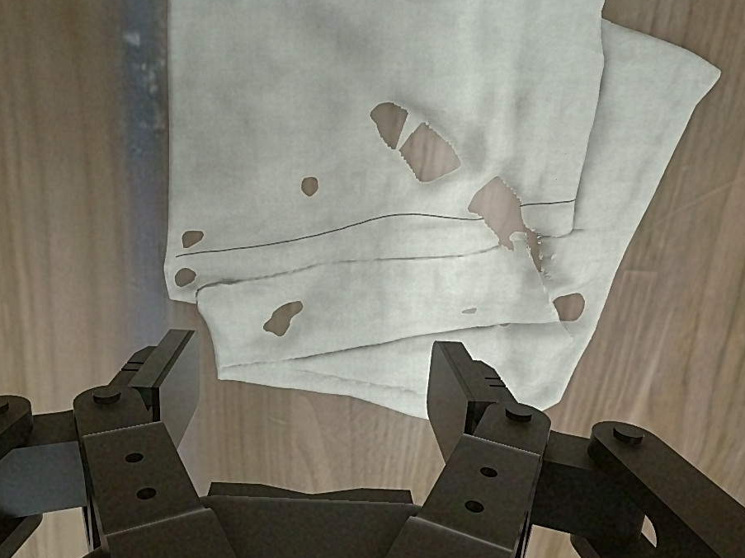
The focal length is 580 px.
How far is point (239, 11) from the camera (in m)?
0.23
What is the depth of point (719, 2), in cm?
23.3
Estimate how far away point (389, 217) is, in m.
0.26
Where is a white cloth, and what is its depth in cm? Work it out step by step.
Pixel: (461, 35)
Edges: (169, 140), (676, 146)
Size in the image = √((676 − 169)² + (146 − 140)²) = 507 px
Real size ≈ 21.6 cm
Distance from the camera = focal length × real size / size in the image = 580 × 21.6 / 507 = 24.7 cm
